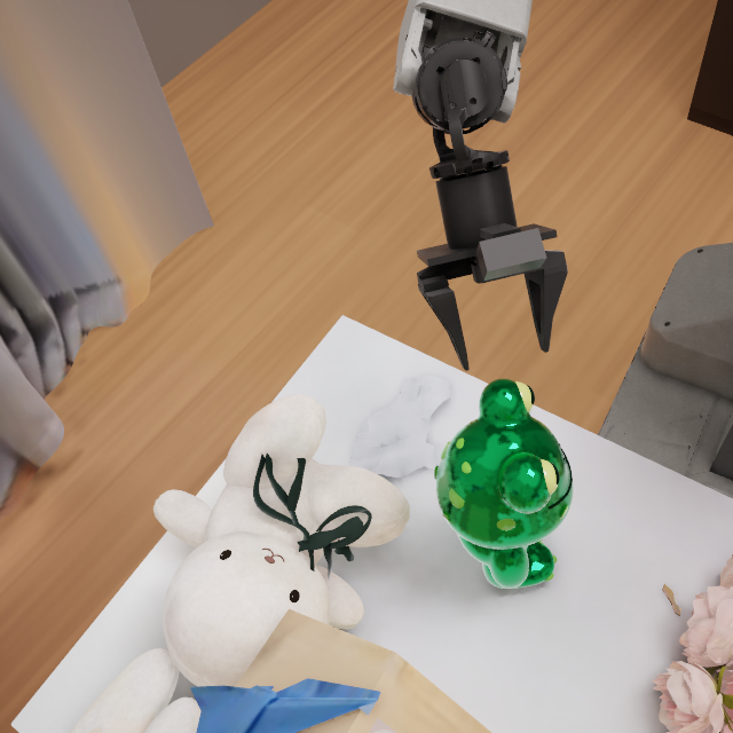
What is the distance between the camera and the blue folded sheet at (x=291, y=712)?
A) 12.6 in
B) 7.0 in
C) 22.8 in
C) 22.8 in
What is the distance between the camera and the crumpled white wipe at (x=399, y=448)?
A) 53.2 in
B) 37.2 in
B) 37.2 in
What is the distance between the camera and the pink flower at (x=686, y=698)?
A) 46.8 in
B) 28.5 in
B) 28.5 in
